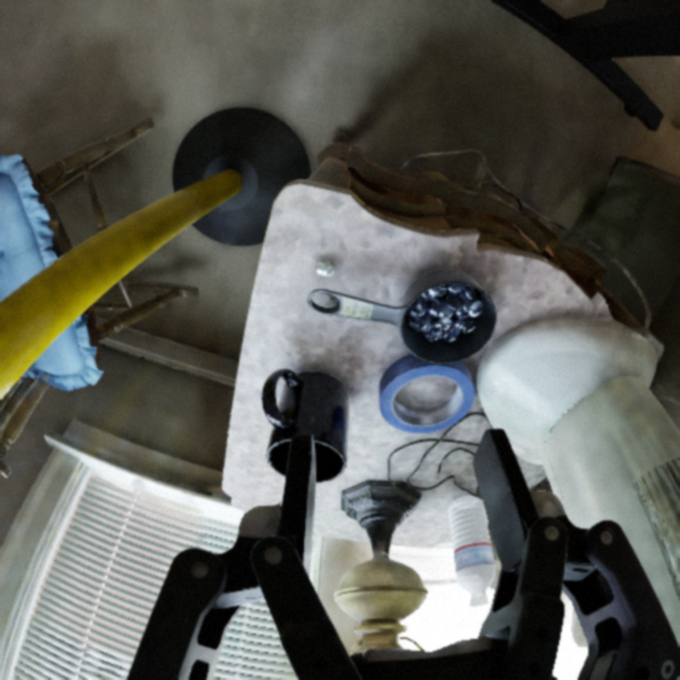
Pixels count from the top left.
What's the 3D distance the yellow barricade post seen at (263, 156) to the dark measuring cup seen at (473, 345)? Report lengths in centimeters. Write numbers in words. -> Sixty-three centimetres.
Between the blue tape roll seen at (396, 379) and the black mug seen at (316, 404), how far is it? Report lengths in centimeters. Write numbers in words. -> Eight centimetres.
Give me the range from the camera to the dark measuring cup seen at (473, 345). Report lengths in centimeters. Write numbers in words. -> Thirty-two centimetres.
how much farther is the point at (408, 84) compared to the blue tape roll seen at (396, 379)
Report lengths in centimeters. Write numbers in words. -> Twenty-seven centimetres.
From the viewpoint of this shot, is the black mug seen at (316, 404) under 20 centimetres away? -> No.
